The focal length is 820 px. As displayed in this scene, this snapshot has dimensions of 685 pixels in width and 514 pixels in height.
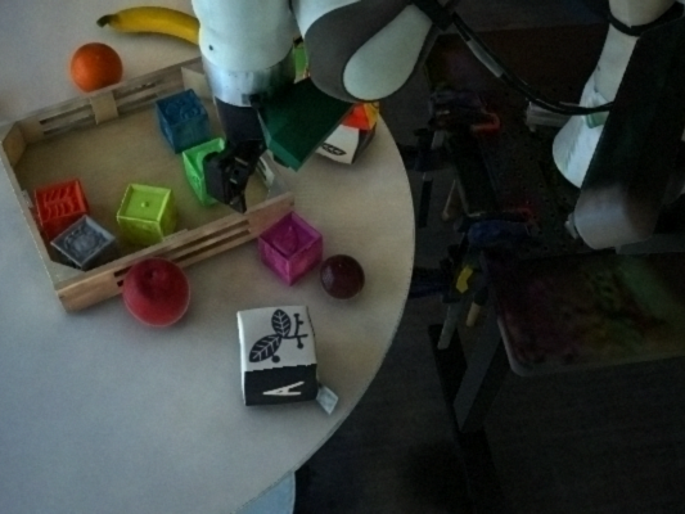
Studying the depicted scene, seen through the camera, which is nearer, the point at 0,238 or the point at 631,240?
the point at 631,240

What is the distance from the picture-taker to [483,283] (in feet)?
3.754

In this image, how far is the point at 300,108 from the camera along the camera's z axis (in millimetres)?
780

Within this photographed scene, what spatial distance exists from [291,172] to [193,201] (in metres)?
0.136

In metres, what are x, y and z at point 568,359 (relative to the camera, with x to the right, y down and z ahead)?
(0.278, 0.126, 1.006)

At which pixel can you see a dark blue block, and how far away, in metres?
(179, 118), 1.076 metres

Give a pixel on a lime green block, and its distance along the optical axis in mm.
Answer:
(140, 221), 986 mm

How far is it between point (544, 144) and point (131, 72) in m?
0.608

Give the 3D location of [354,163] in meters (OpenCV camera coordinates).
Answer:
(0.016, -0.127, 1.117)

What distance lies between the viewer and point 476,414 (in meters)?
1.834

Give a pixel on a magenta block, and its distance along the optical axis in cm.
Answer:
[300, 247], 97.3 cm

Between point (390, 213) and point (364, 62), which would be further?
point (390, 213)

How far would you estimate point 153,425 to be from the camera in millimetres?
895

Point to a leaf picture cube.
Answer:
(287, 338)

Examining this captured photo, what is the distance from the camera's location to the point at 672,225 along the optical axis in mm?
536

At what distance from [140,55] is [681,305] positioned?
836 mm

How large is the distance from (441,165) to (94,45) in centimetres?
52.8

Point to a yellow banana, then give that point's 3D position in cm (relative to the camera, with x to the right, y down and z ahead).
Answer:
(174, 22), at (-24.8, -34.6, 121.6)

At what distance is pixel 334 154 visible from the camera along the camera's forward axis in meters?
1.098

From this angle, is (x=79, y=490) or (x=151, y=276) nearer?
(x=79, y=490)

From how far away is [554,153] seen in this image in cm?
113.8

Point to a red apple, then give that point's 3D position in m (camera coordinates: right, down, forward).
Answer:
[163,300], at (-0.198, 0.048, 0.912)

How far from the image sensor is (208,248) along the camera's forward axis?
1.011 m
